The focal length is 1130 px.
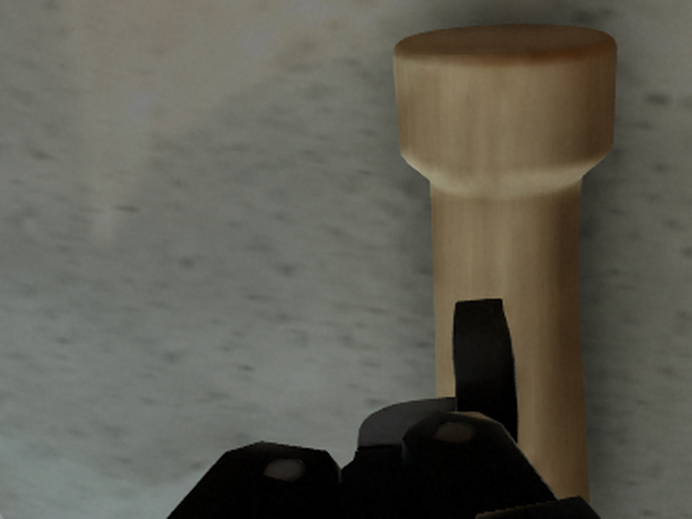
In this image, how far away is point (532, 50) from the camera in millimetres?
186

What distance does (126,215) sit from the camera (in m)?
0.245

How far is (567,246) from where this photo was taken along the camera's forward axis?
0.671ft

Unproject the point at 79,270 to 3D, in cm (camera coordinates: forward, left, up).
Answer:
(25.1, 5.6, -0.3)

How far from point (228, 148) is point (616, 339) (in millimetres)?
91

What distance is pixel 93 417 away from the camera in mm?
264

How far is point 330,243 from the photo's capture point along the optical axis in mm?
242

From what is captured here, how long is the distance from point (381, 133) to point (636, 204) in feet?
0.178

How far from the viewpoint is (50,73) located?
0.776ft

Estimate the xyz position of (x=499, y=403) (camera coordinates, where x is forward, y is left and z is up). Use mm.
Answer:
(133, -18, -17)

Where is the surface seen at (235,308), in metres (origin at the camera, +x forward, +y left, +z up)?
(0.250, 0.024, -0.011)

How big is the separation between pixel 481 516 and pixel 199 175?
151 mm

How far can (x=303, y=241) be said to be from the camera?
24.2 cm

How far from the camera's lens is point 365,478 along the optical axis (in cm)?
12.7

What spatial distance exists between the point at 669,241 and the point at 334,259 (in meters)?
0.071

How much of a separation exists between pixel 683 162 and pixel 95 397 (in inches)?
5.48

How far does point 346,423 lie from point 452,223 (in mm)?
71

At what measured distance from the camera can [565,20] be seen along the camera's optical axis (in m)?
0.219
